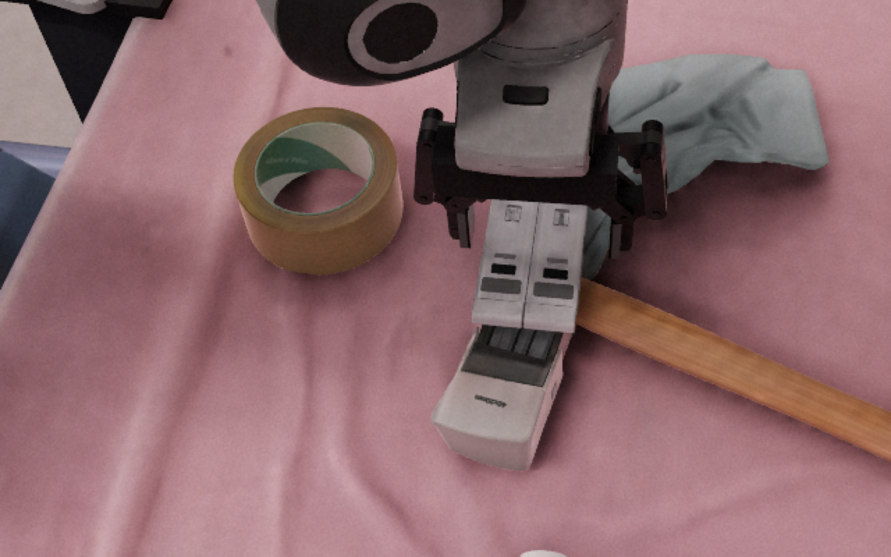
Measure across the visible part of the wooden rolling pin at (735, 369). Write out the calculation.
Real span ≈ 2.7 cm
Endpoints: (727, 389), (745, 348)
Apparent span = √((745 - 727)² + (389 - 348)²) = 45 px
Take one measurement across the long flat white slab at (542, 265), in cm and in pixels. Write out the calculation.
Real span ≈ 6.1 cm
Endpoints: (482, 259), (581, 269)
Apparent span = √((581 - 482)² + (269 - 259)²) = 100 px
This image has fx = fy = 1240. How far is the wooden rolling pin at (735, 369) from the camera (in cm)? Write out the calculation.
Depth = focal length × real span / apparent span = 1240 × 2.7 / 45 = 74.4 cm
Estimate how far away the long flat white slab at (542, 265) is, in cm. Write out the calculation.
Depth = focal length × real span / apparent span = 1240 × 6.1 / 100 = 75.6 cm
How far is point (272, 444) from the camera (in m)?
0.750
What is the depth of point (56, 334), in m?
0.807
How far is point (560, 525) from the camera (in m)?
0.708
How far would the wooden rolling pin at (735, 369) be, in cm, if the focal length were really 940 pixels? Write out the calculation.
Depth = focal length × real span / apparent span = 940 × 2.7 / 45 = 56.4 cm
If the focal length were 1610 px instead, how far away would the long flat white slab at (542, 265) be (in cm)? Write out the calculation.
Depth = focal length × real span / apparent span = 1610 × 6.1 / 100 = 98.2 cm
